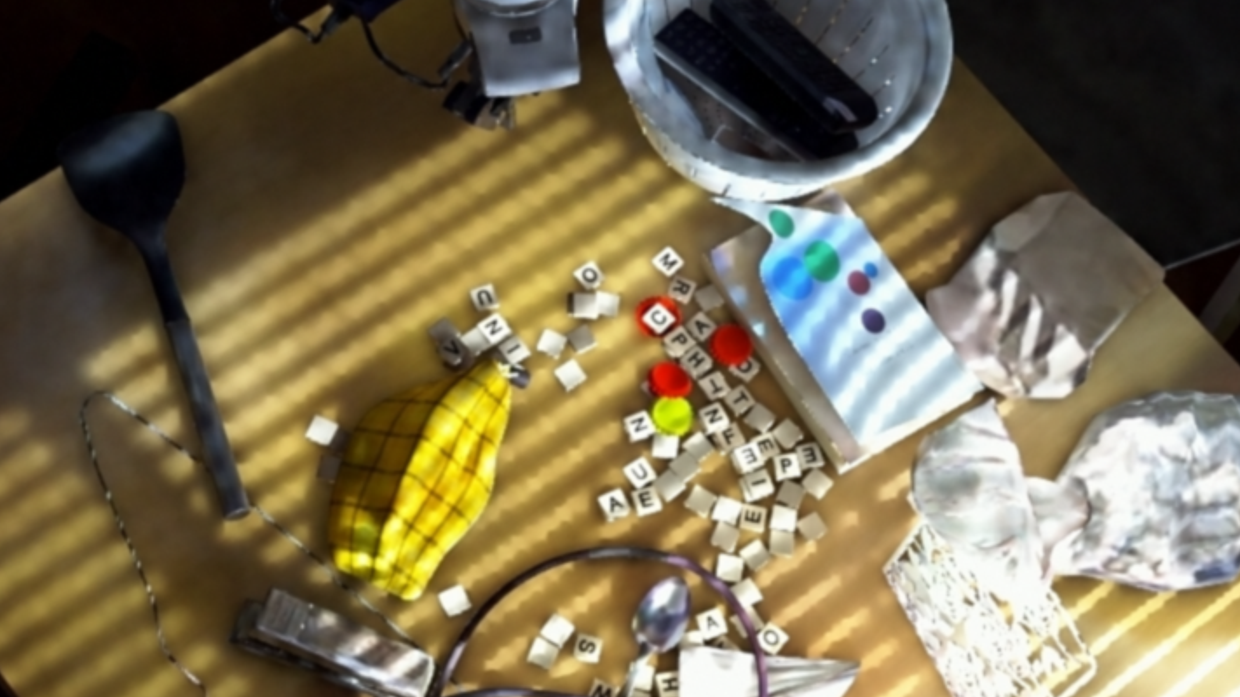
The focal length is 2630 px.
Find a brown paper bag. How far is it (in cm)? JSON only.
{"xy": [1047, 263], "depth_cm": 209.9}
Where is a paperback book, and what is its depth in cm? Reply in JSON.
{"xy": [851, 387], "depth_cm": 198.7}
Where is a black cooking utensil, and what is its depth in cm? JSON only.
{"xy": [110, 183], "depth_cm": 194.7}
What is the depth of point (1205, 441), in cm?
201.3
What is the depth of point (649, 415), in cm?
197.7
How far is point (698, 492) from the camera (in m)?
1.960
